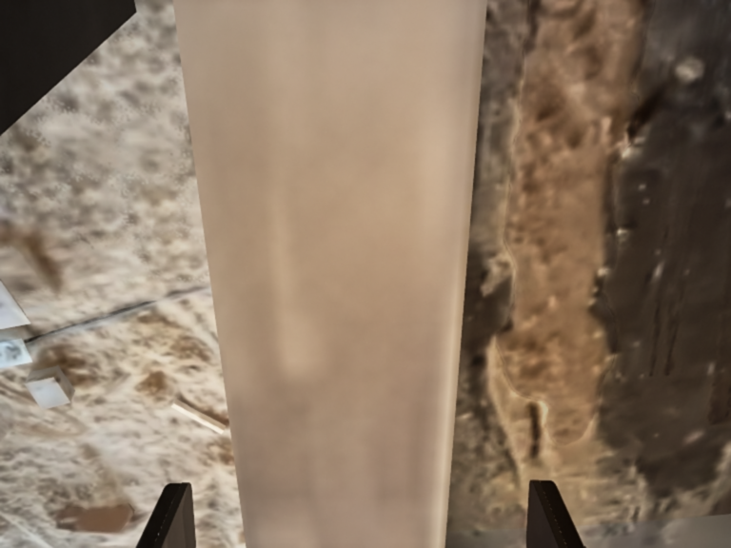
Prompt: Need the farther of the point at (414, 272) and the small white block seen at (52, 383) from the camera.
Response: small white block seen at (52, 383)

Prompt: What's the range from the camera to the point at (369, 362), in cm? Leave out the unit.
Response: 16.4

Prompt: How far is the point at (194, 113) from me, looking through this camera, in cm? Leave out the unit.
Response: 13.4

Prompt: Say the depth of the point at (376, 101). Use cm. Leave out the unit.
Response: 13.3

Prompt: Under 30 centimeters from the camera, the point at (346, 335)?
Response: Yes

